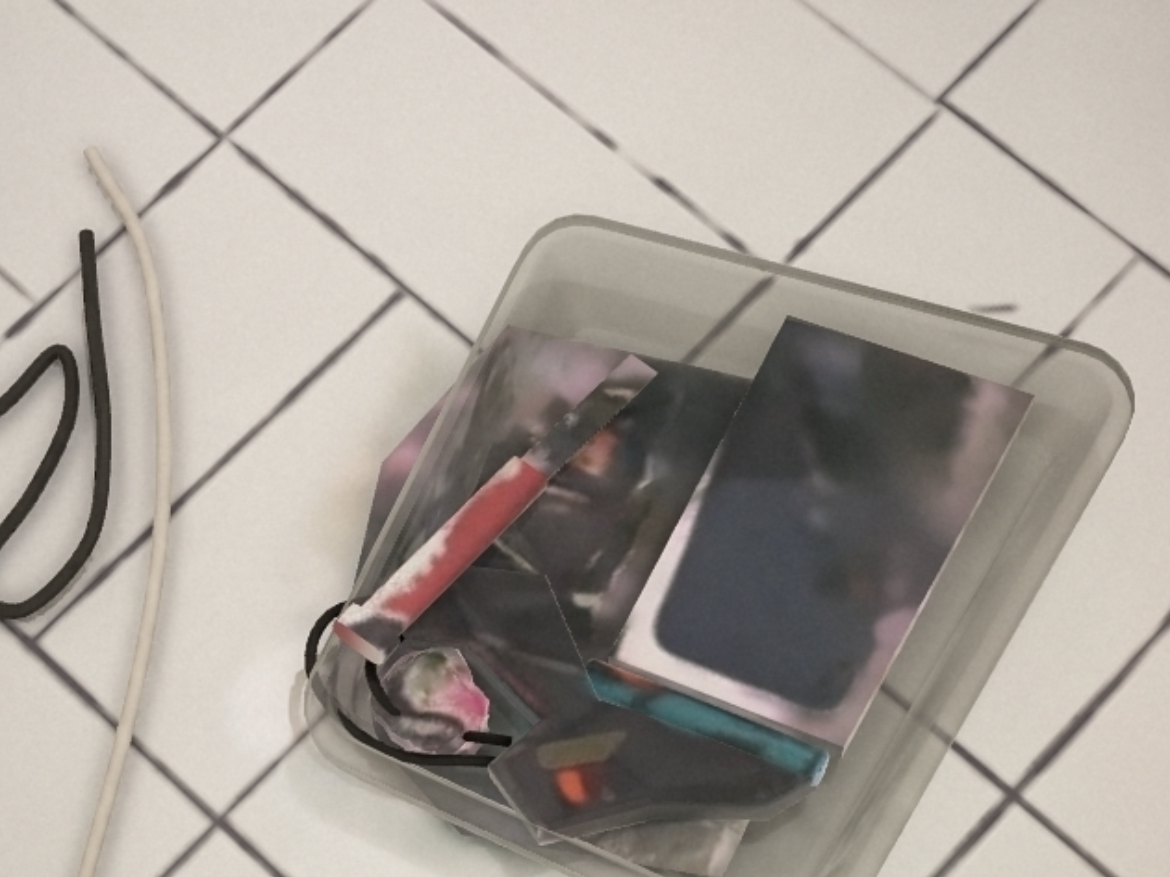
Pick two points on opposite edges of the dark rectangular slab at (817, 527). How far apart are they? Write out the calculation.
True size ≈ 9.2 cm
Opposite edges: (706, 469), (934, 588)
Size in the image = √((934 - 706)² + (588 - 469)²) = 257 px
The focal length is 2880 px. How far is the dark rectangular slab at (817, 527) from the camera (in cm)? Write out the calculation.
Depth = focal length · true size / size in the image = 2880 · 9.2 / 257 = 103.1 cm
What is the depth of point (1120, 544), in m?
1.060
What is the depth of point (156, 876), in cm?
103.3
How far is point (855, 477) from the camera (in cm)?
103.9
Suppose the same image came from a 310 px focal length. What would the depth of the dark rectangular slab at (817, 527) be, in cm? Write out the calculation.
Depth = focal length · true size / size in the image = 310 · 9.2 / 257 = 11.1 cm
